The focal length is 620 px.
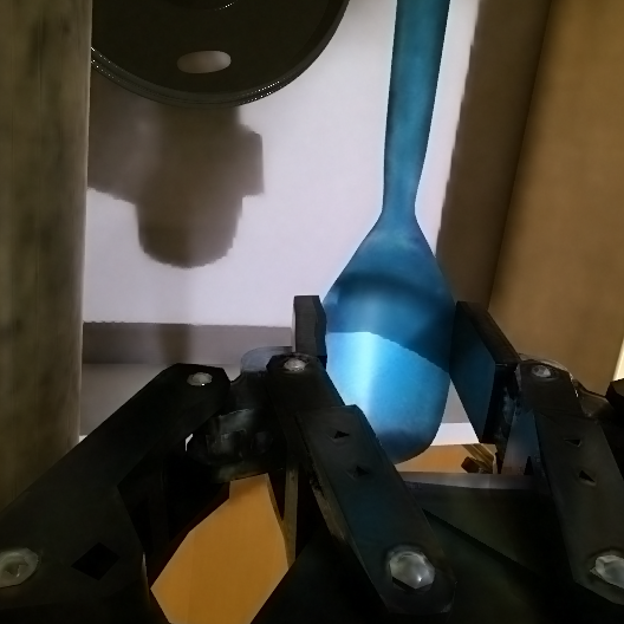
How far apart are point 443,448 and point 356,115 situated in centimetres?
108.7

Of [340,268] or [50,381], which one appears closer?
[50,381]

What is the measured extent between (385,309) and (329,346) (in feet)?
0.064

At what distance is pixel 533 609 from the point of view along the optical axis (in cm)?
7.9

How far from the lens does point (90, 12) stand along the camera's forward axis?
0.112 metres

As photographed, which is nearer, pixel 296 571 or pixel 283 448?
pixel 296 571

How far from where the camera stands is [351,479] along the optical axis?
0.291 feet

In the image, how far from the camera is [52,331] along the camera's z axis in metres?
0.116

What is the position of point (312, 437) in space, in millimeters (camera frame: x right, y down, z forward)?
(0, 20, 97)

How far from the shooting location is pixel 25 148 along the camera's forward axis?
102 millimetres

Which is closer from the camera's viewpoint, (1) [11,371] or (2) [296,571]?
(2) [296,571]

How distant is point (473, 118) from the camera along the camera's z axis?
256mm

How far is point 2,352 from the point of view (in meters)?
0.110

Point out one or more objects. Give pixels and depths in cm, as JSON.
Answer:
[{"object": "blue spoon", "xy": [408, 298], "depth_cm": 17.3}]

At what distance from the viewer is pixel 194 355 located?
255 mm

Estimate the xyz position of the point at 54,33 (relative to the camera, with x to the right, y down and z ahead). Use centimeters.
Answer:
(-4.2, -4.5, 10.1)

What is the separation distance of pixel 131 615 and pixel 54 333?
0.056 metres

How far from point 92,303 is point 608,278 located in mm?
190
